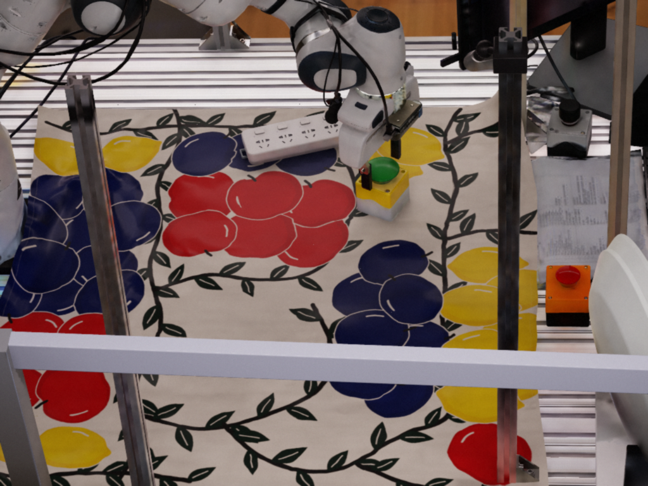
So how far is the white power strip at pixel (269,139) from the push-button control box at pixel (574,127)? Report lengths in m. Best guess: 0.54 m.
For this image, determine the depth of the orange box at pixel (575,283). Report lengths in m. Estimated at 3.72 m.
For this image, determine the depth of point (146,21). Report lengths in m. Maybe 4.80 m.
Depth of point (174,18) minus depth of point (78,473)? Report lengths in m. Point (174,18) is farther by 1.27 m.
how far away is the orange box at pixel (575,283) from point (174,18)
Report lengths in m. 1.46 m or so.
